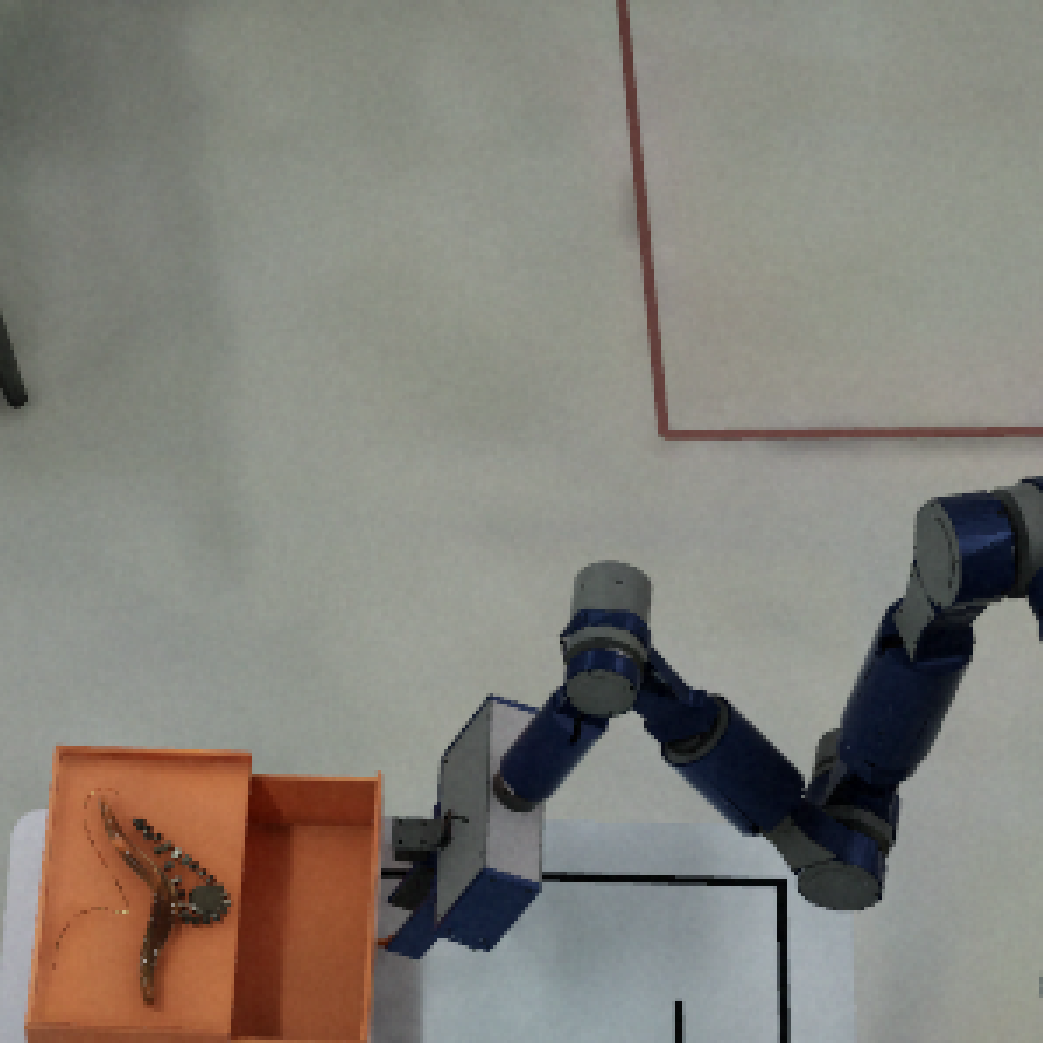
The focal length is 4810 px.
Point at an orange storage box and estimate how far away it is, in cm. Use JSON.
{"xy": [278, 838], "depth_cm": 351.6}
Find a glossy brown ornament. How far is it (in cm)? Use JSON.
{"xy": [152, 869], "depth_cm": 338.7}
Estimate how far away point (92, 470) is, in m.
4.740
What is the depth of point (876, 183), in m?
4.996
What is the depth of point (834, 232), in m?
4.954
